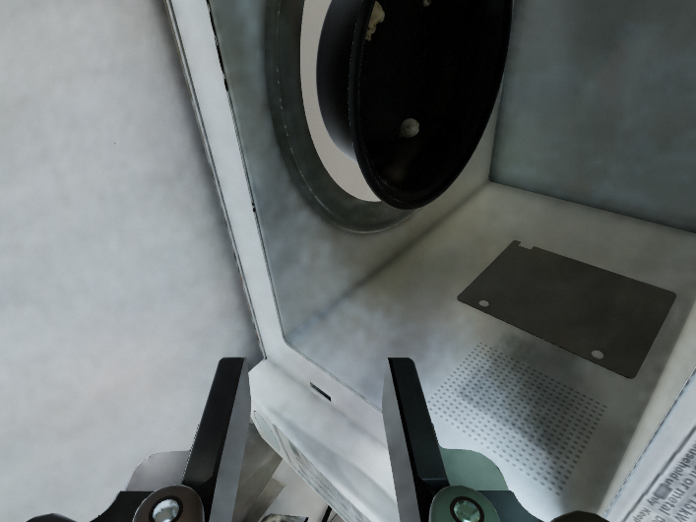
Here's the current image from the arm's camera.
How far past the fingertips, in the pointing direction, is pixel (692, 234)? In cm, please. 26.8 centimetres
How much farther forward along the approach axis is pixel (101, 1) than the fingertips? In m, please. 0.168 metres
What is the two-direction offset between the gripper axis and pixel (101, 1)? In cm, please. 11.0 centimetres left; 9.6 centimetres up
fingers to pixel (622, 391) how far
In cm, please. 25.8 centimetres
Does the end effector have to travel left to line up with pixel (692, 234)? nope
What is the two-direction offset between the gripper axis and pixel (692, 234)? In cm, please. 34.8 centimetres right; 8.6 centimetres down
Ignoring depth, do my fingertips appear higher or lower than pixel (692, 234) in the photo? lower
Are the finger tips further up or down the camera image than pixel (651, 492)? up
